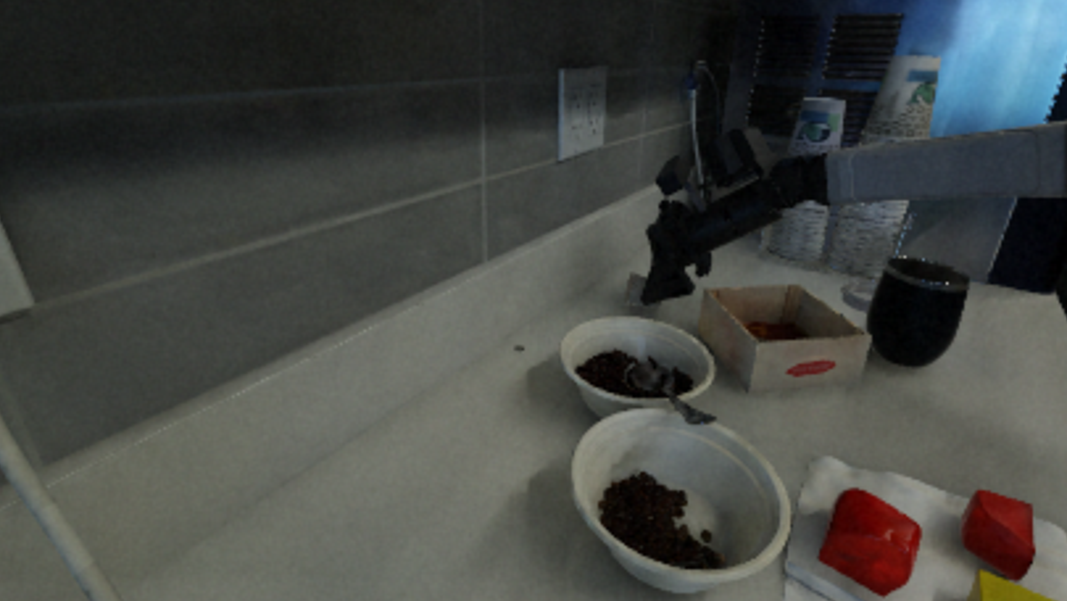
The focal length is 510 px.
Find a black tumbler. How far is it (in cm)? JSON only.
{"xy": [928, 296], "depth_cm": 55.4}
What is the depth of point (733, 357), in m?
0.576
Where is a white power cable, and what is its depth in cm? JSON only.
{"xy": [61, 536], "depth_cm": 22.4}
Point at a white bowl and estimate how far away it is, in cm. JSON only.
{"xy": [652, 441], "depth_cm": 43.4}
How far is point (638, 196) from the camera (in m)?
0.882
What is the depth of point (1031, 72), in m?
0.718
